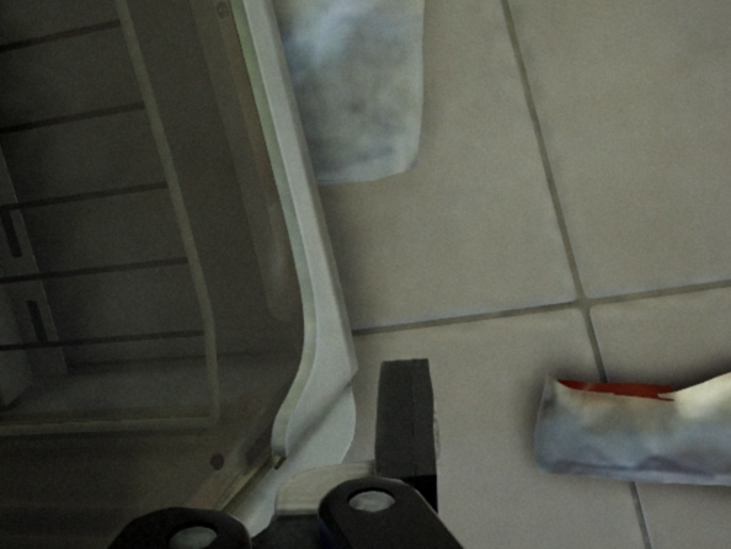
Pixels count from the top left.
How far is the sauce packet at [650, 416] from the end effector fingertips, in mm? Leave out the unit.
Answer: 165
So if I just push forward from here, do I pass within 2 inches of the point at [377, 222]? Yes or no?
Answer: yes
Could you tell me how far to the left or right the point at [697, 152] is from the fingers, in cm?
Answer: 5.4 right
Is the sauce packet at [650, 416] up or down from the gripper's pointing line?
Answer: down
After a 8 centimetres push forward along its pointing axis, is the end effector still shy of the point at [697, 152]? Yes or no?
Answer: yes
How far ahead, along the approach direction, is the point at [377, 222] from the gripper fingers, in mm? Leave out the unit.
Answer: 177
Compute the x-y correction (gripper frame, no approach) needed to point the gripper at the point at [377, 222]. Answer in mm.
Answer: 32 left and 23 down
